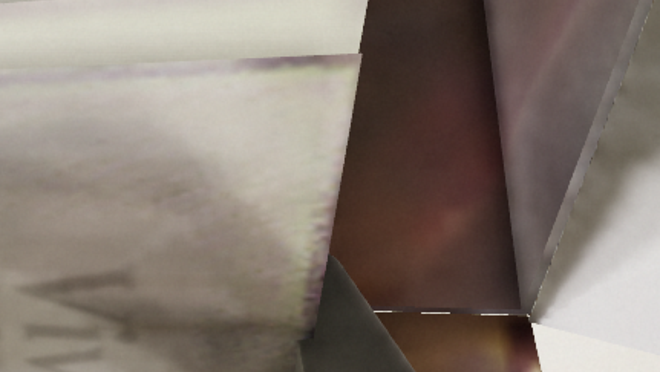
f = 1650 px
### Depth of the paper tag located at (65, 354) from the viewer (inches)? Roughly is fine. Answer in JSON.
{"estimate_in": 4}

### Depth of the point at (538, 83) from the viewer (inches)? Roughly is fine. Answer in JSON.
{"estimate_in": 5}

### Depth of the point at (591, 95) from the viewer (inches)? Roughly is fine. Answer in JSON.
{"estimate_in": 4}

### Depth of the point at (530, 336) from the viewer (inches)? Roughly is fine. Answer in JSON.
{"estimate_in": 5}

